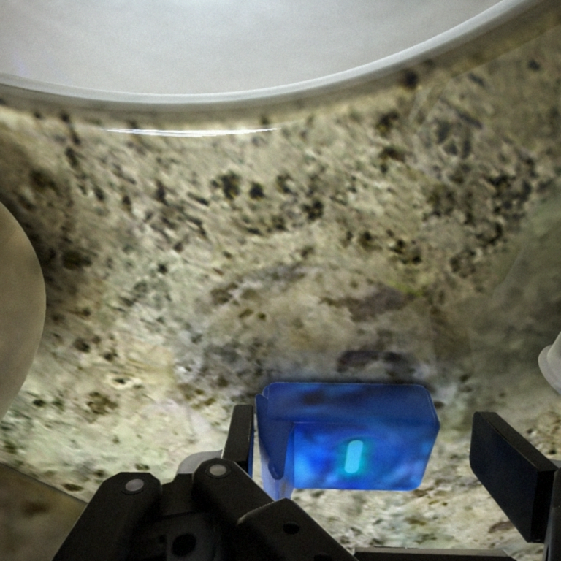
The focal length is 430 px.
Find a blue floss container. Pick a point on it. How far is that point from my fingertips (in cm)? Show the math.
Where the fingertips would meet: at (357, 419), depth ≈ 16.0 cm
Blue floss container: at (353, 424), depth ≈ 14.2 cm
Ahead = object depth − fingertip depth = 14.2 − 16.0 = -1.8 cm
Right of the fingertips ≈ -0.4 cm
Down from the fingertips ≈ -0.4 cm
Distance = √(ahead² + right² + down²) = √((-1.8)² + (-0.4)² + (-0.4)²) = 1.9 cm
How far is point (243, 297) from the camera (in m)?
0.136
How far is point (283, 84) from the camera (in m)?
0.153
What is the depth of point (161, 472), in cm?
19.0
